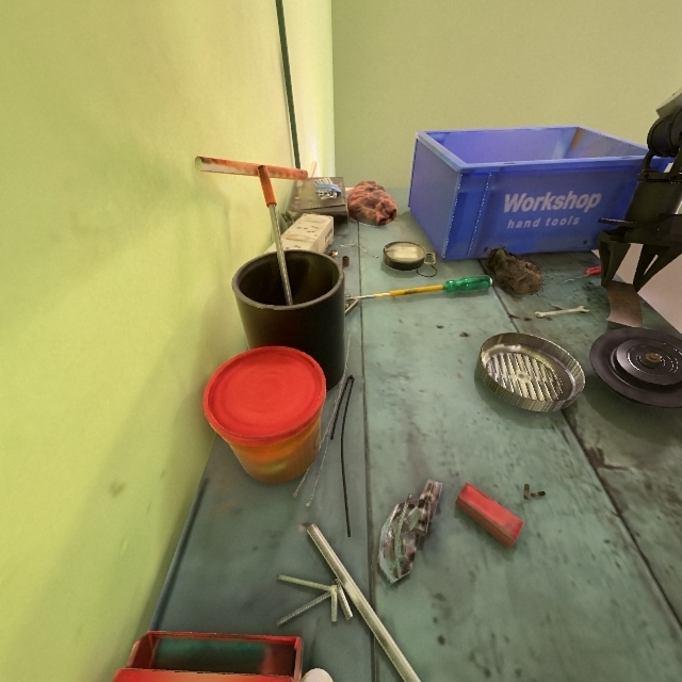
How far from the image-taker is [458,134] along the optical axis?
2.344ft

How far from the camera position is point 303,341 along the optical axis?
1.118 ft

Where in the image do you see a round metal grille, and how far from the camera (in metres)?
(569, 373), 0.415 metres

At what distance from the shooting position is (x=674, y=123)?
1.411 feet

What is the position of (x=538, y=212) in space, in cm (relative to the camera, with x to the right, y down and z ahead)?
(35.2, -22.8, 59.7)

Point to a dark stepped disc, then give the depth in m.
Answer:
(632,361), 0.381 m

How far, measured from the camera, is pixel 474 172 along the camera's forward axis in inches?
20.94

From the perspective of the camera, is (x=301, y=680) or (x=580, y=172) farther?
(x=580, y=172)

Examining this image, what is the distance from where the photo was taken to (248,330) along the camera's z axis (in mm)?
351

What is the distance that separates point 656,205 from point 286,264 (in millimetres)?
522

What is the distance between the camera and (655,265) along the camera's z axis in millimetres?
500

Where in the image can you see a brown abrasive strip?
(626,301)

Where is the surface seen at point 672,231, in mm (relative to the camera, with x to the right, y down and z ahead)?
(412, -135, 416)

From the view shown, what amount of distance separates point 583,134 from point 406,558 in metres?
0.891

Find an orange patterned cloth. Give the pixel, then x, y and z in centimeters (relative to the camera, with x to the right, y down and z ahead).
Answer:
[359,201], at (4.4, -33.0, 79.6)

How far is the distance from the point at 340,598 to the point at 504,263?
1.723ft

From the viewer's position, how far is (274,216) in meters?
0.378

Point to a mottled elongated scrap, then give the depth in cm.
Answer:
[391,546], 27.7 cm

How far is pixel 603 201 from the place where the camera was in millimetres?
597

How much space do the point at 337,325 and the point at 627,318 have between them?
45.0cm

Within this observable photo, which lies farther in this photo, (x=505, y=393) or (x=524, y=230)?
(x=524, y=230)
